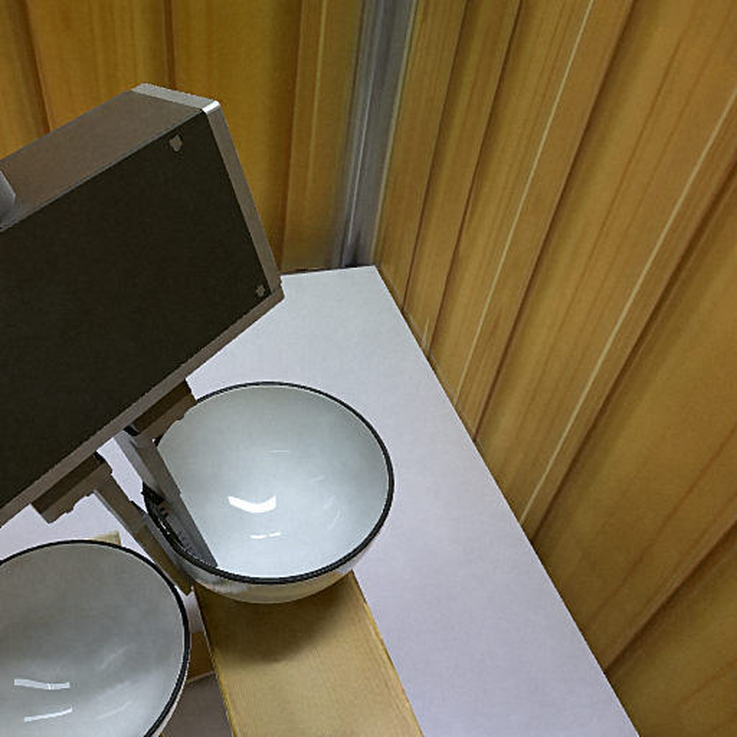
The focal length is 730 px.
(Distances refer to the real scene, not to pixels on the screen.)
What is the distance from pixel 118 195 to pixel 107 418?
7.1cm

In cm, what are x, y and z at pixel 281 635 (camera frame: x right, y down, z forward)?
(-4.2, 13.0, 35.3)

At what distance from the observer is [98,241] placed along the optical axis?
0.207 meters

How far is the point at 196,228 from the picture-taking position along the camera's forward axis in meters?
0.230

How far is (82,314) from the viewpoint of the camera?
0.212 metres

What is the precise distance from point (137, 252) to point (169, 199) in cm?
1.9

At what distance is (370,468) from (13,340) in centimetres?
19.9

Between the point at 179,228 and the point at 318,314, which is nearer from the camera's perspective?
the point at 179,228

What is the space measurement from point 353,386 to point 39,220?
1.741 ft

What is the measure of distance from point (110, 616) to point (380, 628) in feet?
0.763

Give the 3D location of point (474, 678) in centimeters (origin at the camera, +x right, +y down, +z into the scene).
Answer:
(7.7, 22.5, 52.8)

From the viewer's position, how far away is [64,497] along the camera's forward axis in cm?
23.4

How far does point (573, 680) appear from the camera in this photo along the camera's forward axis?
53.8 cm

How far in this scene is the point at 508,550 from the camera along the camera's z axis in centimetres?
60.8

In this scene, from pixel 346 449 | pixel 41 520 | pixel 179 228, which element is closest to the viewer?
pixel 179 228

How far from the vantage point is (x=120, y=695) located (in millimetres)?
356

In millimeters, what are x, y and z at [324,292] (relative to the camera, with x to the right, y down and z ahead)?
(-49, -84, 809)

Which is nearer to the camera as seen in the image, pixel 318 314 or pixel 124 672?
pixel 124 672

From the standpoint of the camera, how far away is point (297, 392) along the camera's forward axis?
374mm

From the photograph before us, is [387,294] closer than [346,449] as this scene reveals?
No

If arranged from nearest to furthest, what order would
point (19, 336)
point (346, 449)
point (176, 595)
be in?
point (19, 336), point (176, 595), point (346, 449)

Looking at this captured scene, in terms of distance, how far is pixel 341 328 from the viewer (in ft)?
2.531

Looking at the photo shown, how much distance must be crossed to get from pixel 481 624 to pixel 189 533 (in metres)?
0.329
